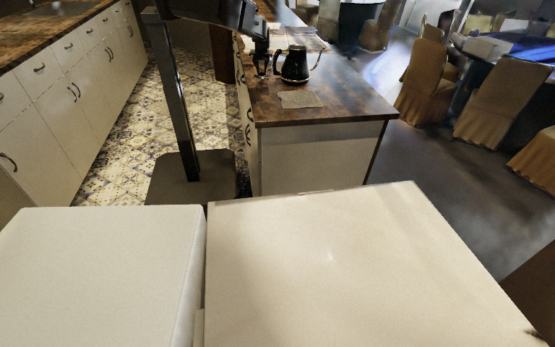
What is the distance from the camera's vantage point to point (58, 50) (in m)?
1.856

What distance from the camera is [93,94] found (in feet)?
7.494

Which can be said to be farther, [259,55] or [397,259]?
[259,55]

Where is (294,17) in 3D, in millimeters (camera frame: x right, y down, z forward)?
(166, -1526, 2541)

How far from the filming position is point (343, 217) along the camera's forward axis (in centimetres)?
89.0

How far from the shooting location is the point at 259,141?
1143 mm

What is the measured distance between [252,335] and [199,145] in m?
2.187

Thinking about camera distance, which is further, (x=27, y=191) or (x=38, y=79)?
(x=38, y=79)

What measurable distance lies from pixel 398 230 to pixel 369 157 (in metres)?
0.546

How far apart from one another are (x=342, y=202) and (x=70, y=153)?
1.997m

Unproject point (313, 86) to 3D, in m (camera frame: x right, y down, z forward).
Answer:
(0.184, -0.448, 1.332)

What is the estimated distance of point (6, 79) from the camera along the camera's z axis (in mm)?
1403

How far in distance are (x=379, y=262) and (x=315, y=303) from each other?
0.770ft

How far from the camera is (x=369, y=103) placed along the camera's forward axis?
1.213 m

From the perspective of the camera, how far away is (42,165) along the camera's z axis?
5.274 ft

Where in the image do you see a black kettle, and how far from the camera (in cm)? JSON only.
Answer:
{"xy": [297, 55], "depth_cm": 124.0}

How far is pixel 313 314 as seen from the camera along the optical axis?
65.4 cm

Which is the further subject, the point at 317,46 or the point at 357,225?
the point at 317,46
